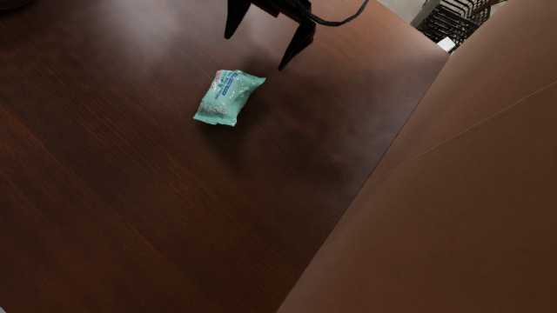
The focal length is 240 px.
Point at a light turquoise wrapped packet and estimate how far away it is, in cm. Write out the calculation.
Pixel: (229, 96)
Opposite edges: (210, 87), (243, 105)
Size in pixels = √((243 - 210)² + (105 - 87)²) = 38 px
Physical size ≈ 5.6 cm
Distance from the camera = focal length · physical size / size in pixels = 240 · 5.6 / 38 = 35.4 cm
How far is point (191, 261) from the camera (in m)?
0.328
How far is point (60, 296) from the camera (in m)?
0.295
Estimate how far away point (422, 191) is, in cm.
20.2
